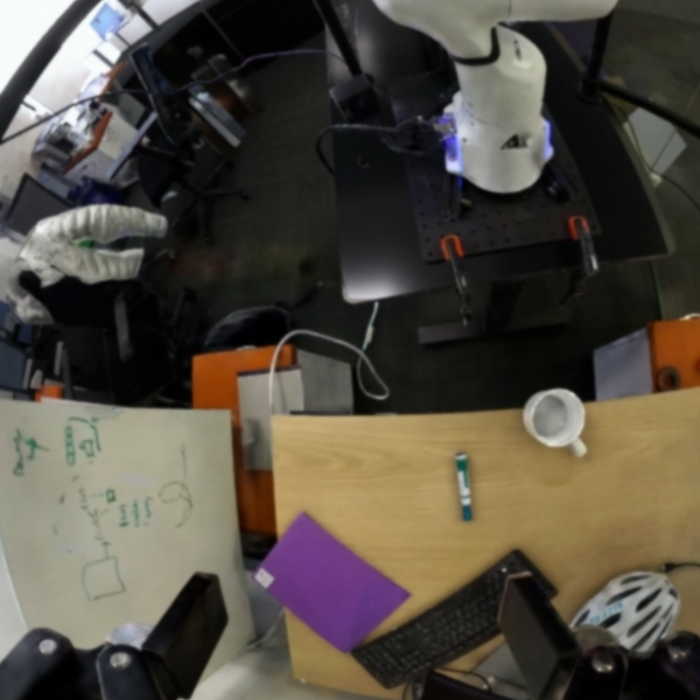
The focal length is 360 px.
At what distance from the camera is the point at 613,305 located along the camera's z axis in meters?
1.186

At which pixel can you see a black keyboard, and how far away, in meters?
(467, 618), 0.533 meters

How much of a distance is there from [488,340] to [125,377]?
1.584 m

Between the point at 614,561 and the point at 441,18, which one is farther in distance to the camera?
the point at 614,561

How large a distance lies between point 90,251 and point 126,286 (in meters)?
0.286

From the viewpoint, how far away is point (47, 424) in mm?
424

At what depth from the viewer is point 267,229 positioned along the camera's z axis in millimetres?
1788

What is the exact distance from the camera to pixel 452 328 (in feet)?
4.442

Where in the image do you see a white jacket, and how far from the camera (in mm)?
[41,249], 883 mm

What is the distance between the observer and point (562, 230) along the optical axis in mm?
472

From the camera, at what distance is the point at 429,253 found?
545 millimetres

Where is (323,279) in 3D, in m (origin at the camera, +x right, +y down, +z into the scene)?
(-0.123, -0.327, 1.632)

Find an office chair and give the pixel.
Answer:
(156, 158)

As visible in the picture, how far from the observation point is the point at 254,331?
1362 millimetres

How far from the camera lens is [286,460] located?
2.382ft

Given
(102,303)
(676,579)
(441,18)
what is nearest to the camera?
(441,18)

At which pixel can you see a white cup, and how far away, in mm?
[547,413], 548 mm

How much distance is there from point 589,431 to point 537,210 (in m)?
0.402

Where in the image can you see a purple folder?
(322, 596)

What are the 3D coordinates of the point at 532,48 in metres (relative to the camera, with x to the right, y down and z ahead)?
(0.204, -0.339, 0.262)

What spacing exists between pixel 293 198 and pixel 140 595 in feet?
5.911

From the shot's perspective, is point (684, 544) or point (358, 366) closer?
point (684, 544)
